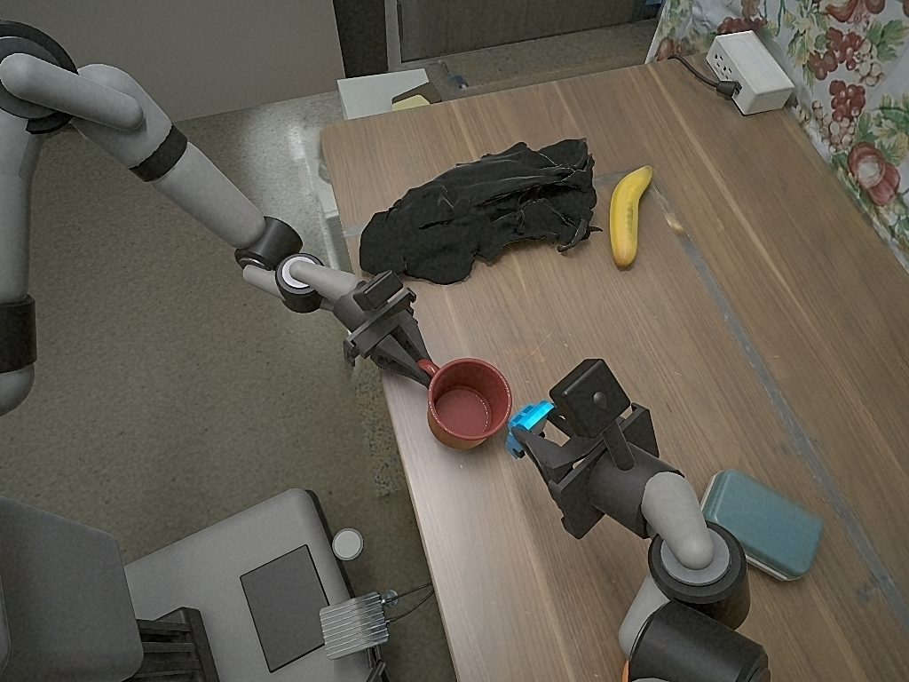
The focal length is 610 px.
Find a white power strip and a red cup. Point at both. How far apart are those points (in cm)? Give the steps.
White power strip: at (757, 94), depth ≈ 93.7 cm
Red cup: at (471, 402), depth ≈ 73.6 cm
Offset across the image ≈ 63.7 cm
Depth offset = 93.7 - 73.6 = 20.1 cm
Straight-line distance = √(offset across the image² + depth offset²) = √(63.7² + 20.1²) = 66.8 cm
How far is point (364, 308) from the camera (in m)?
0.637
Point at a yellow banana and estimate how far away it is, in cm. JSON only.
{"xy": [642, 178], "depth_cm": 87.3}
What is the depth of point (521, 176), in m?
0.833
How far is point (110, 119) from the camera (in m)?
0.545
